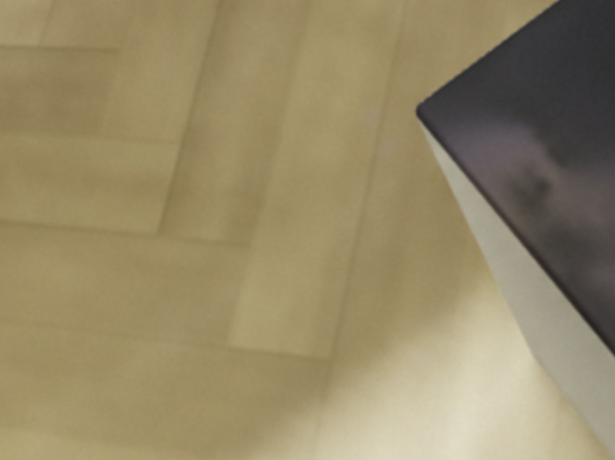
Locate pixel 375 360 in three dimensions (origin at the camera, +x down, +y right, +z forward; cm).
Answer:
(10.4, 5.4, 82.9)

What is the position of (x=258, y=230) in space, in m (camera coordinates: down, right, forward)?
(0.000, -0.042, 0.909)

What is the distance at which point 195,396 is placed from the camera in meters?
0.87

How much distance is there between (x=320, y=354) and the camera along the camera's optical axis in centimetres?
84.6

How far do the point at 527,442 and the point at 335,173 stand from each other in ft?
0.93

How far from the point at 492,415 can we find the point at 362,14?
1.271ft

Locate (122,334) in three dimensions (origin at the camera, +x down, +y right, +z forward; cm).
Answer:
(9.0, -15.9, 91.4)

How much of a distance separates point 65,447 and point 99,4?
0.44 metres

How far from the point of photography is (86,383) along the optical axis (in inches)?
35.71

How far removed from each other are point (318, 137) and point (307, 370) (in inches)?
8.23

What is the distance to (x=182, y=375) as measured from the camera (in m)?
0.88

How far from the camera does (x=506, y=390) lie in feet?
2.58

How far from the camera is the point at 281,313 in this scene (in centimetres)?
87.2

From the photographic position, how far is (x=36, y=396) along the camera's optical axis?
0.92 metres

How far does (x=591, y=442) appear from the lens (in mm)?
750

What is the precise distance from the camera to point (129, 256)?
3.087ft

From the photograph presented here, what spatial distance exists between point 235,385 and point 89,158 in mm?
275
